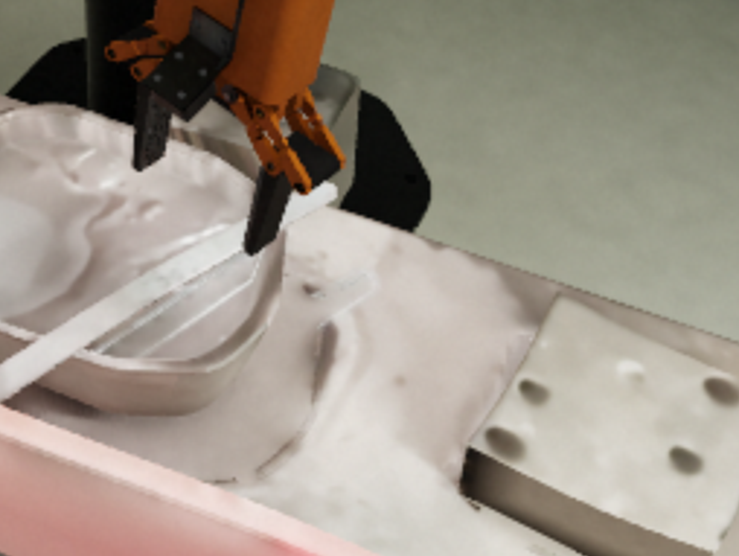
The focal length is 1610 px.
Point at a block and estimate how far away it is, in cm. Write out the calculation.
Position in the image: (562, 438)
Edges: (568, 546), (668, 347)
Span in pixels = sqrt((668 - 568)**2 + (546 - 347)**2) = 223 px
True span ~ 13.5 cm
Depth = focal length * true span / span in pixels = 1610 * 13.5 / 223 = 97.5 cm
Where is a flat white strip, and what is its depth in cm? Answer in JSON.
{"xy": [21, 368], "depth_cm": 92.2}
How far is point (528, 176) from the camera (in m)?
2.241
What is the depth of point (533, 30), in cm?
247.0
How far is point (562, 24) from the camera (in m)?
2.480
